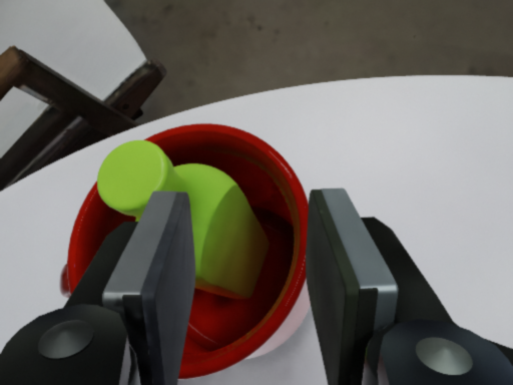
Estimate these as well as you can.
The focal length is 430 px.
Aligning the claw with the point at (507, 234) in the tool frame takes 122 mm right and 58 mm down.
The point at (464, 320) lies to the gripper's right.
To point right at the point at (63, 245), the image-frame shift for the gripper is down.
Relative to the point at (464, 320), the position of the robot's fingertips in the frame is higher.
